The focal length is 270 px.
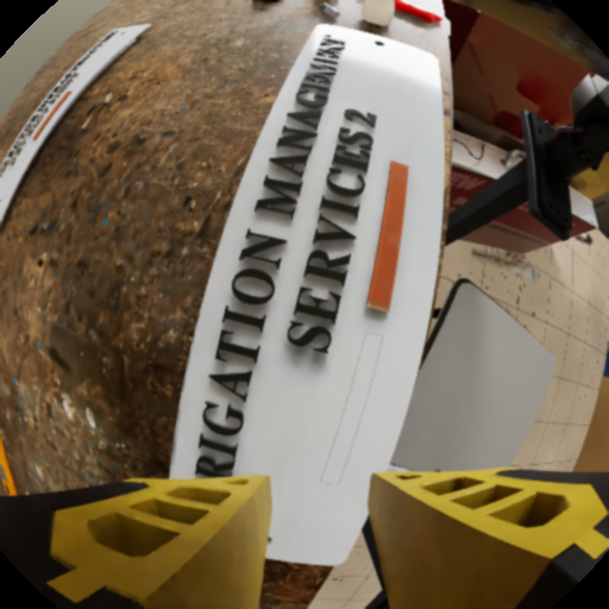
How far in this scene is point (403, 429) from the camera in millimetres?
435

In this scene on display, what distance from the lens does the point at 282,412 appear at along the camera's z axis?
0.141m

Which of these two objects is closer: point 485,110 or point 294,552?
point 294,552

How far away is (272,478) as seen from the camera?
5.41 inches

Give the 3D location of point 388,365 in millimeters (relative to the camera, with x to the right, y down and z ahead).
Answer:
(47, 35, 145)

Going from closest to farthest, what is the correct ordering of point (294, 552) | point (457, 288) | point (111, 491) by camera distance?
point (111, 491)
point (294, 552)
point (457, 288)

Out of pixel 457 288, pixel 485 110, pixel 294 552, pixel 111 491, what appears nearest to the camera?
pixel 111 491

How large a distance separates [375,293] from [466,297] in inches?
16.41

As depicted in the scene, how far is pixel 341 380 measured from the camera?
0.471 feet

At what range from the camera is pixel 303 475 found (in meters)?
0.138

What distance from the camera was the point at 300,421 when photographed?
0.141m

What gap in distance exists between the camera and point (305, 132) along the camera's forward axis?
151 mm

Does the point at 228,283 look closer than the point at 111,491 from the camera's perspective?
No

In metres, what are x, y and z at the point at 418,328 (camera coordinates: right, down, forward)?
(0.066, 0.014, 0.147)

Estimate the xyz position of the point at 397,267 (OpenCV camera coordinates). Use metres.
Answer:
(0.054, -0.022, 0.149)

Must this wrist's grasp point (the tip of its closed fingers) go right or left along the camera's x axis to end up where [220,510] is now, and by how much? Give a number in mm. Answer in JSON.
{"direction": "left", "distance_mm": 18}

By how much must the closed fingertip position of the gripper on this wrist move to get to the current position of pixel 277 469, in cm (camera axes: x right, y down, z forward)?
(-2.0, 4.4, 7.4)

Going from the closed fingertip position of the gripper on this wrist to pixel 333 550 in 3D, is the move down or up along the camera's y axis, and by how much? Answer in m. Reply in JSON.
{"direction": "down", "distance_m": 0.120}

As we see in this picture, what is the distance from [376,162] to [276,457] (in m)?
0.193

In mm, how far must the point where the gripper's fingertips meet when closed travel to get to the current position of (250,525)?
31

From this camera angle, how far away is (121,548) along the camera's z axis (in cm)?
2.1

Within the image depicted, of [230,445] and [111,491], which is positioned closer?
[111,491]

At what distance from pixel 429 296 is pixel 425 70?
0.218 metres

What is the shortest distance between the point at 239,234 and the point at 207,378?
0.084 m

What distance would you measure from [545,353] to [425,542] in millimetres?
709

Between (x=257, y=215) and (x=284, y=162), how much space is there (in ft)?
0.127

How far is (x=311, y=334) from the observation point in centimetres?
14.2
